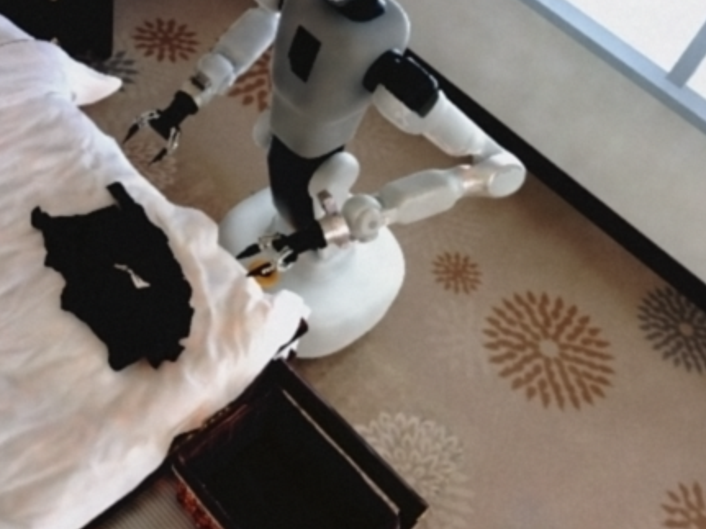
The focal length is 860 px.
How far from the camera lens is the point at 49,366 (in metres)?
1.859

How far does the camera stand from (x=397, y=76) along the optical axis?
181.1 centimetres

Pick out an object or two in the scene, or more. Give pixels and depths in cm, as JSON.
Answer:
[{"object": "rectangular basket", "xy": [271, 515], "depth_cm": 194.7}]

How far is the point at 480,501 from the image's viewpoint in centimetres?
260.8

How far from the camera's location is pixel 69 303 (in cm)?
192.4

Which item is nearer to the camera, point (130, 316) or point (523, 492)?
point (130, 316)

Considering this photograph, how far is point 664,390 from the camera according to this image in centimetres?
303.9

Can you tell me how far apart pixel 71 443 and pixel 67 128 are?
3.082 feet

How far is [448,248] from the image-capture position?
10.445 feet

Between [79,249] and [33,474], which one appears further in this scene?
[79,249]

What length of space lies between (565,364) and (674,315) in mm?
538

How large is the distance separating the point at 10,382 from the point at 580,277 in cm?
215.2

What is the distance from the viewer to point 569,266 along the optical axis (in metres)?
3.279

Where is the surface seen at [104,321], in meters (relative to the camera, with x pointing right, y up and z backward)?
(-0.575, -0.132, -1.933)

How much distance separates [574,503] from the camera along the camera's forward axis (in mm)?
2687

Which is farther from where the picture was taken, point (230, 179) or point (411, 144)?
point (411, 144)

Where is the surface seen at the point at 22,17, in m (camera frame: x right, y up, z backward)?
(-1.132, 0.847, -2.862)

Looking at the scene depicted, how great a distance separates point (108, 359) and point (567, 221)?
6.854 ft
